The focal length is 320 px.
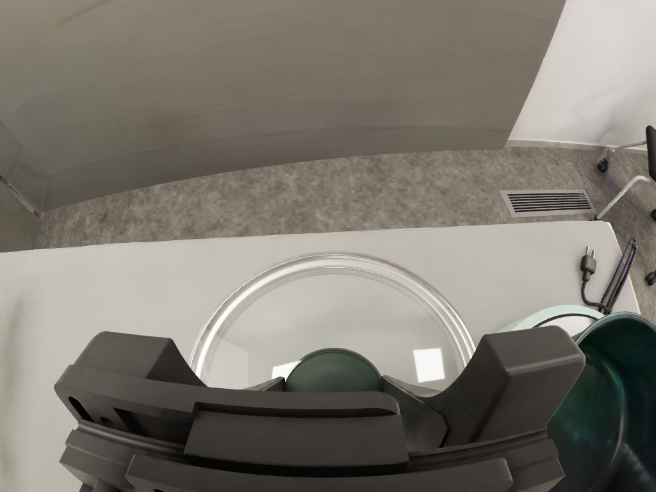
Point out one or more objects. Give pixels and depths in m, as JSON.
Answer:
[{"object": "office chair", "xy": [653, 172], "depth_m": 0.837}, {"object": "black power cord", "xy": [591, 262], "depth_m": 0.344}]

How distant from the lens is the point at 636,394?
19.6 cm

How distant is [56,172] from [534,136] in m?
2.400

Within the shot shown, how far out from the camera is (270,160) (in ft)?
4.492

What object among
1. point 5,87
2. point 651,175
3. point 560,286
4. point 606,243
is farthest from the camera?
point 651,175

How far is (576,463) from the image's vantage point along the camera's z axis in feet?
0.640

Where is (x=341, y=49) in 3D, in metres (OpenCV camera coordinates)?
(0.044, -0.631, 0.908)

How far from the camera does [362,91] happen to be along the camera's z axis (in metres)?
1.082

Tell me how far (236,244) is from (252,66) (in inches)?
31.74

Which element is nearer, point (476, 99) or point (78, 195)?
point (476, 99)

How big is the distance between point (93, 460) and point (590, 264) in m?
0.505

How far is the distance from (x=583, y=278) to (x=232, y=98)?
44.31 inches

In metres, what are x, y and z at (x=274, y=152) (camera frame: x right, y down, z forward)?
(-0.228, -0.399, 1.325)

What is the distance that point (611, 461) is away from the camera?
0.610 ft

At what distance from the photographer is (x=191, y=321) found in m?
0.343

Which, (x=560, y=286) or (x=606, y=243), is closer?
(x=560, y=286)

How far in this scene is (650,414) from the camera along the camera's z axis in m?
0.170

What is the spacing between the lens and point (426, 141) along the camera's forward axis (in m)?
1.365
